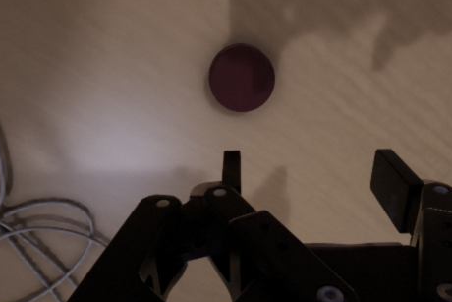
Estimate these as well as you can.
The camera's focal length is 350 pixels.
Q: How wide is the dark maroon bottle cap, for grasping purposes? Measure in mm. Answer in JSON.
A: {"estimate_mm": 41}
